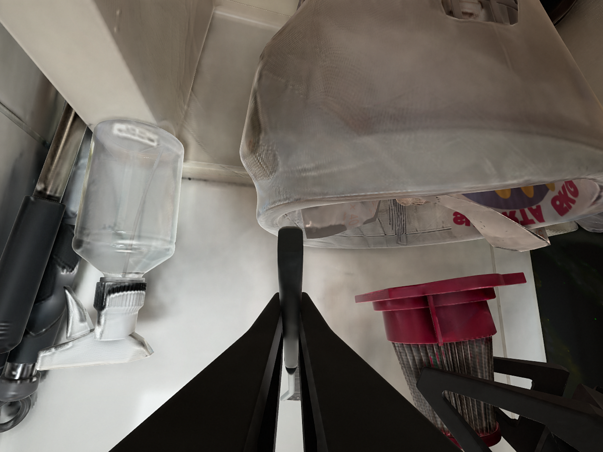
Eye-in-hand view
Query: Should the hand be moved left or right to match up with the clear spray bottle at [110, 239]?
Result: left
Query: Is the long pale paper strip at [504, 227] on the gripper's right or left side?
Result: right
Query: How far forward must the end effector still travel before its fingertips draw even with the clear spray bottle at [110, 239]?
Result: around 4.2 in
Query: Left or right: which way must the jaws travel to line up with the black handle at [31, 256]?
Result: left
Query: Give the along-axis distance from the fingertip plane to the long pale paper strip.
Result: around 5.7 in
Query: find the forward offset of the black handle at [31, 256] from the fingertips along the approach axis
Result: around 4.2 in
